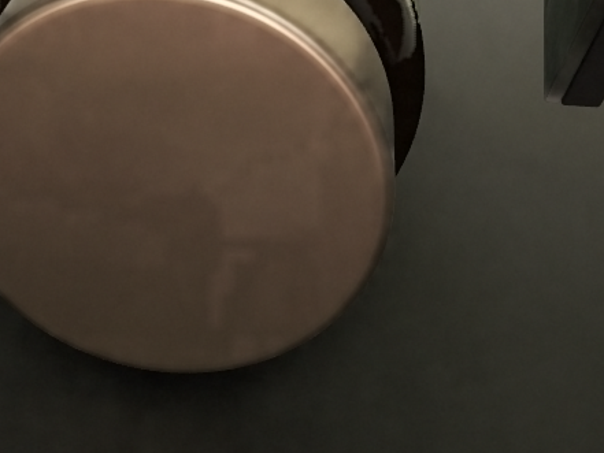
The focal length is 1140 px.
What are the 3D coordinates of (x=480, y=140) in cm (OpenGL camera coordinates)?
(3.4, 1.7, -22.6)

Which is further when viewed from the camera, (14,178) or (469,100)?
(469,100)

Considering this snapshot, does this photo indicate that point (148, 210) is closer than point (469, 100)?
Yes

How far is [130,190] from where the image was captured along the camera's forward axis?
0.439 ft

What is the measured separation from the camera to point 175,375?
157 mm

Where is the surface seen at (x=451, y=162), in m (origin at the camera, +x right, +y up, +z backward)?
(0.027, 0.012, -0.217)

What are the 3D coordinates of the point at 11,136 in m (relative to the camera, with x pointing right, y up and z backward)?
(-0.034, 0.011, -0.131)

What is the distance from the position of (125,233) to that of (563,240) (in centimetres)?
9.0

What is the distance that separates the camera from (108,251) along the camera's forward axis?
139 millimetres

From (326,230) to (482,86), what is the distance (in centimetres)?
11.9

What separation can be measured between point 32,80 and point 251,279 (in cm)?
3.6

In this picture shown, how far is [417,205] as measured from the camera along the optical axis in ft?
0.67

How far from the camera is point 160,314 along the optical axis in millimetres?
144

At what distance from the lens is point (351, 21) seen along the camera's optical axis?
13.6 centimetres

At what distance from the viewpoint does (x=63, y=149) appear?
131 mm

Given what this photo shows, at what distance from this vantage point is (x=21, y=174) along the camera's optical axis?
0.438ft

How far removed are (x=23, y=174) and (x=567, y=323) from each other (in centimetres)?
8.9

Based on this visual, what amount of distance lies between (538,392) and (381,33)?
0.182 feet

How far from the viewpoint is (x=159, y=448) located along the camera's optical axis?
145mm

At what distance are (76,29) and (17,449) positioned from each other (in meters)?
0.05
